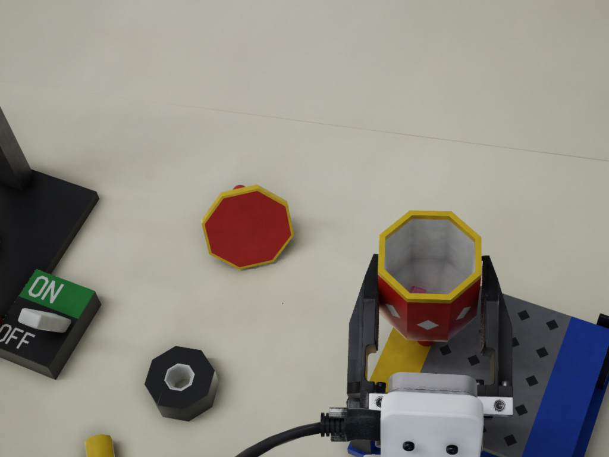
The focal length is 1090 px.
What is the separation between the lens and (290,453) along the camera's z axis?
712mm

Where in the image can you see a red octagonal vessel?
(453, 247)

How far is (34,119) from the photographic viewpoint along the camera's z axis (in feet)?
2.902

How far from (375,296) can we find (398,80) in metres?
0.333

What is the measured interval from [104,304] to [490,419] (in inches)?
12.46

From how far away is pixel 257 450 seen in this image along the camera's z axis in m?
0.528

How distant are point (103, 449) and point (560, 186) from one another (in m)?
0.378

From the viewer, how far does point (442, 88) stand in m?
0.868

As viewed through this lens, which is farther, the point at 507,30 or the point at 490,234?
the point at 507,30

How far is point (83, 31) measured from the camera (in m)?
0.934

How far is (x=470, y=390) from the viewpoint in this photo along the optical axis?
0.502 metres

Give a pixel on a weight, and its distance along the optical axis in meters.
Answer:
[168,397], 0.718 meters

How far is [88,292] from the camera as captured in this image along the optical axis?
30.21 inches

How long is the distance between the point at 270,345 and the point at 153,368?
8.3 centimetres

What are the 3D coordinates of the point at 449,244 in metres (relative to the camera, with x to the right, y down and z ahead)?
(0.081, 0.009, 0.610)

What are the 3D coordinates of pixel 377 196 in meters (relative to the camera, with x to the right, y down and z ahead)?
(0.055, -0.024, 0.817)

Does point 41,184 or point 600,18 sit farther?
point 600,18

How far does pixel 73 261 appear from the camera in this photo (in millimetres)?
807

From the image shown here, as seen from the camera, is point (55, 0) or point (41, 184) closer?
point (41, 184)
